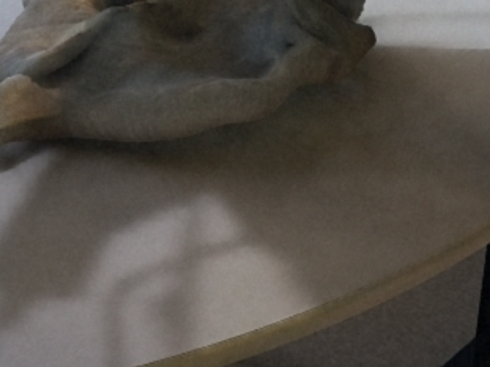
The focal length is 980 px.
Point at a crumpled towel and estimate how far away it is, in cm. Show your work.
Position in the image: (241, 11)
Endpoints: (3, 36), (360, 15)
Size in pixels = √((360 − 3)² + (36 − 15)²) = 358 px
Real size ≈ 18.8 cm
Distance from the camera = focal length × real size ÷ size in pixels = 980 × 18.8 ÷ 358 = 51.5 cm
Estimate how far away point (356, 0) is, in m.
0.538
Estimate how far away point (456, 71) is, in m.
0.523
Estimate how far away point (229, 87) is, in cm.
44.2
